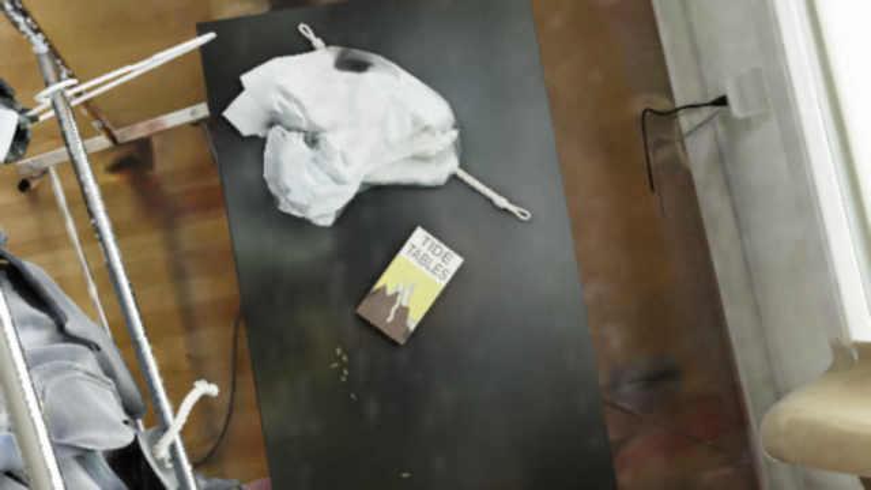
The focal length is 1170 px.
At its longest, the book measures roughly 0.17 m.
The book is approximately 0.09 m in width.
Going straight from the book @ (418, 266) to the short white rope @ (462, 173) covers 0.17 m.
